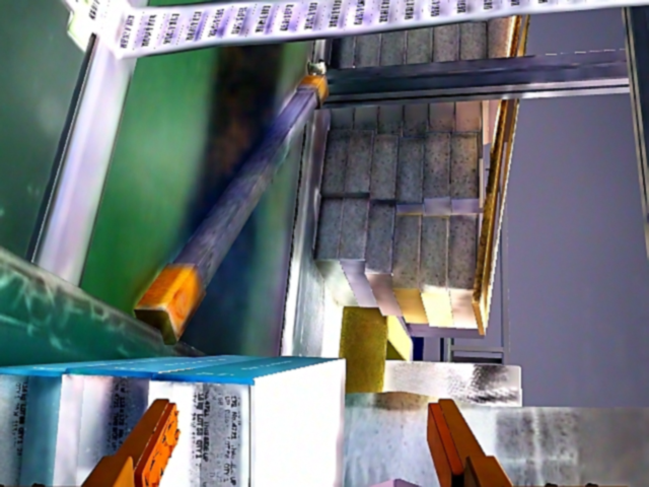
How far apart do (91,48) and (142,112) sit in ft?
0.23

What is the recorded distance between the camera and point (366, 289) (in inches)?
36.48

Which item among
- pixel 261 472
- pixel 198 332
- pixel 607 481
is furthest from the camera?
pixel 607 481

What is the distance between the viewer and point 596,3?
1.101ft

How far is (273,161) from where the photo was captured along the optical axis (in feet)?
2.06

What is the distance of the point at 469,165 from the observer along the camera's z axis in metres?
0.85

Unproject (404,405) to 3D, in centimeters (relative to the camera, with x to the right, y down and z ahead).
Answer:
(9.5, 19.3, 74.4)

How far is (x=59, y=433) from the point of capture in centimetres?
25.2

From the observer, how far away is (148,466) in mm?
151

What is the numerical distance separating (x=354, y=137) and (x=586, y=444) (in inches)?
20.07

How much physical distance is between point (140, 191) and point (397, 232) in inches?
18.88

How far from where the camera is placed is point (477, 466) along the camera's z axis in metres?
0.14

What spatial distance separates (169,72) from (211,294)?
0.19 m

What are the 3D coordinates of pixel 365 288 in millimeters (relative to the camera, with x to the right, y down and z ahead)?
(61, 67, 923)

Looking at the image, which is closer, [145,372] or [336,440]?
[145,372]

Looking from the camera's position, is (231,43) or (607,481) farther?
(607,481)

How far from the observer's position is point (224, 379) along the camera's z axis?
0.24 meters

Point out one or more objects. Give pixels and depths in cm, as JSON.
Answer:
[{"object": "bar", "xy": [209, 249], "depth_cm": 48.2}, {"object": "cardboard sheets", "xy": [498, 136], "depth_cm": 84.2}]
